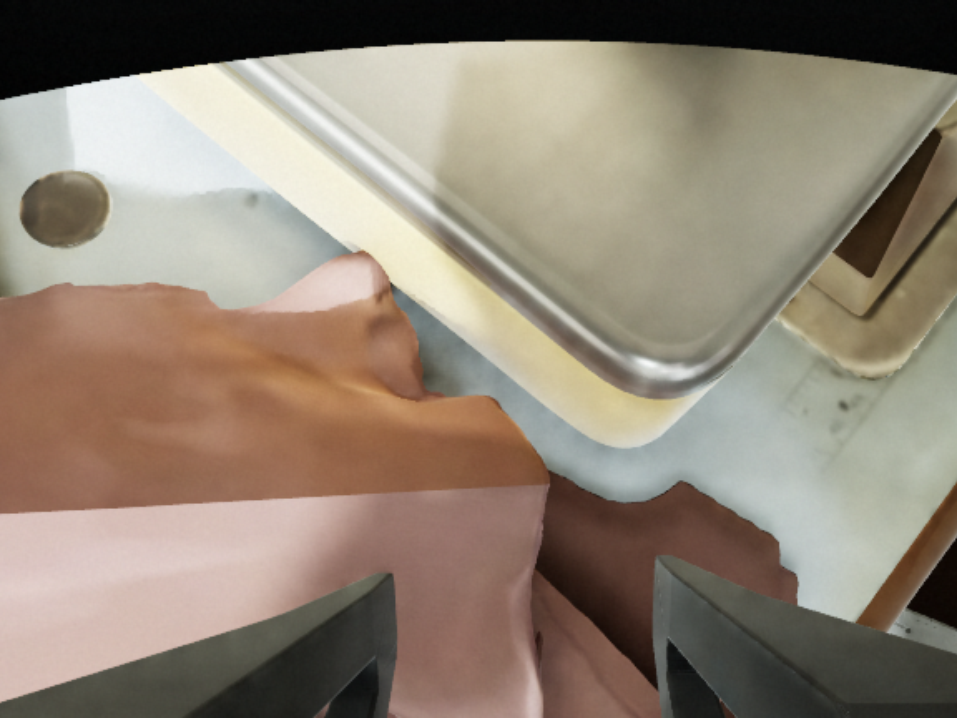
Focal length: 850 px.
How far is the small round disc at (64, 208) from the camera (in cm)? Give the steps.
Real size ≈ 2.5 cm
Opposite edges: (34, 239), (96, 177)
Size in the image = √((96 - 34)² + (239 - 177)²) = 88 px
Distance = focal length · real size / size in the image = 850 · 2.5 / 88 = 24.1 cm
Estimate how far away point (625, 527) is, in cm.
21.8
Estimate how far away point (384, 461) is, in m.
0.166
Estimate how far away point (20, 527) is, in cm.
15.0
